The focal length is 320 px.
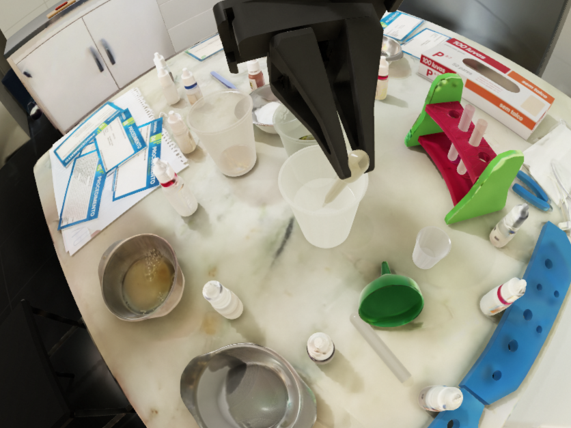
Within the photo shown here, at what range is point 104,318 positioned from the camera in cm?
29.1

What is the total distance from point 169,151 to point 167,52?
1553mm

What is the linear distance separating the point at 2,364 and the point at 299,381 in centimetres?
96.0

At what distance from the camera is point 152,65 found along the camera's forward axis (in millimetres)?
1574

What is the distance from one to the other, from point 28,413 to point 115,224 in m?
0.690

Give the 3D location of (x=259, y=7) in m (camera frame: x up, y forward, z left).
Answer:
(0.099, 0.129, 0.014)

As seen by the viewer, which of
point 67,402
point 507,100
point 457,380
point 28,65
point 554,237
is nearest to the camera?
point 457,380

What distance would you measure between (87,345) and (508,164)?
1.465 meters

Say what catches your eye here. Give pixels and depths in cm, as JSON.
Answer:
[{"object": "steel bowl", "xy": [134, 291], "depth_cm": 29.7}, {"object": "blue rack", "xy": [521, 334], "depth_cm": 21.3}, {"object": "instruction card", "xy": [128, 137], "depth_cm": 43.1}, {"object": "thin plastic dropper", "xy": [360, 162], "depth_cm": 15.1}, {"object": "green funnel", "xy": [380, 310], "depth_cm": 26.2}]

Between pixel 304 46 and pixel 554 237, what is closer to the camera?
pixel 304 46

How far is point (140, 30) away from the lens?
1378 millimetres

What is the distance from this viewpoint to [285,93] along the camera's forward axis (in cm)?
18.0

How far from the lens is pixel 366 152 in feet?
0.508

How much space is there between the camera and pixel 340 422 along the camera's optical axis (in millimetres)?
217

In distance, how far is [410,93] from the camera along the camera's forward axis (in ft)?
1.357

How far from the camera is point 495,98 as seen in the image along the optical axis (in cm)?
35.0

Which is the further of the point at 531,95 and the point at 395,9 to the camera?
the point at 531,95

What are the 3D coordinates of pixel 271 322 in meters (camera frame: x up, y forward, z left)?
(-0.097, 0.272, 0.013)
